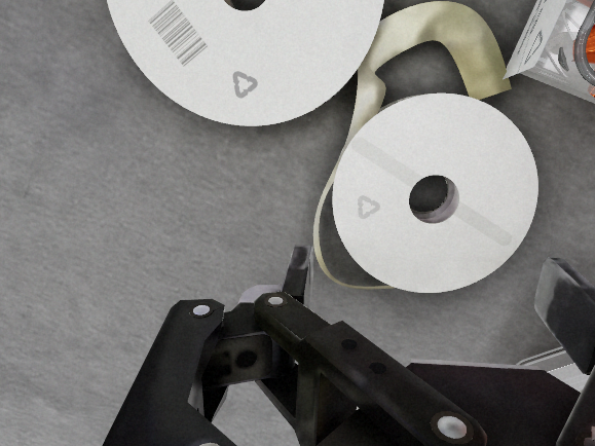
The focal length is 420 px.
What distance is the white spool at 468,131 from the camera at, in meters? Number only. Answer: 0.159
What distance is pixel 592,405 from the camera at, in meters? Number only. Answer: 0.074
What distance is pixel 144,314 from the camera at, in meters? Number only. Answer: 0.219
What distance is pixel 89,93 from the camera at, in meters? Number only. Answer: 0.189
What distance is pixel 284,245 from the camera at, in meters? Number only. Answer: 0.200
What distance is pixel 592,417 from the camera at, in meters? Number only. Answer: 0.071
